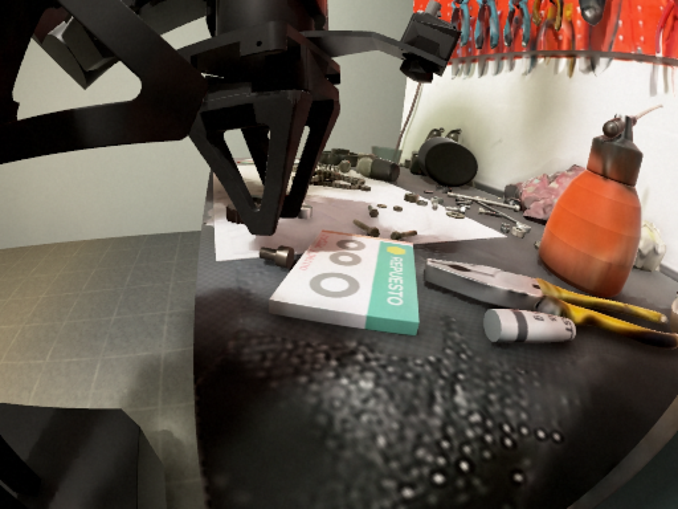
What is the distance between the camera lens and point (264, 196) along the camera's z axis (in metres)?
0.154

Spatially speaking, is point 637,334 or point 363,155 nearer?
point 637,334

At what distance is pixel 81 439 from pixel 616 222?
0.987 m

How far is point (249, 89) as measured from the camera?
0.394 feet

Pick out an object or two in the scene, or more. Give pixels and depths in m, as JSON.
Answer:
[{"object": "metal pin", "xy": [281, 259], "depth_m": 0.177}, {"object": "orange oil can", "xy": [600, 227], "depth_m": 0.166}, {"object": "black cylinder", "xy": [436, 161], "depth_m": 0.515}, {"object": "small white cylinder", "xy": [501, 332], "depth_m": 0.122}, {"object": "yellow handled pliers", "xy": [473, 285], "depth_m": 0.159}]

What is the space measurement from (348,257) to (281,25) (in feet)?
0.429

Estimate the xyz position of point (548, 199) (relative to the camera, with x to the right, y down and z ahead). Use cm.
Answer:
(30.3, -7.9, 37.4)

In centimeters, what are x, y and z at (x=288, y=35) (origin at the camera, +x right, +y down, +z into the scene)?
(-2.1, -8.9, 10.3)

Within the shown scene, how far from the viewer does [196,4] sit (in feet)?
0.458

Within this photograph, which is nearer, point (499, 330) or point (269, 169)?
point (499, 330)

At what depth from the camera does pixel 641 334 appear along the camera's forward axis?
119mm

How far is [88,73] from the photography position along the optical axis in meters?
0.239

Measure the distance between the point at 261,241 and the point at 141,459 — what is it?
0.679m

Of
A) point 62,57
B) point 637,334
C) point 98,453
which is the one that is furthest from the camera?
point 98,453

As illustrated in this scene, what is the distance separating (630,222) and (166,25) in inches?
15.01

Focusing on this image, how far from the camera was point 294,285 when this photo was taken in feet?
0.492

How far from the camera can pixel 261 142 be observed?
0.190m

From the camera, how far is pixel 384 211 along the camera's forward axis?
32.6 centimetres
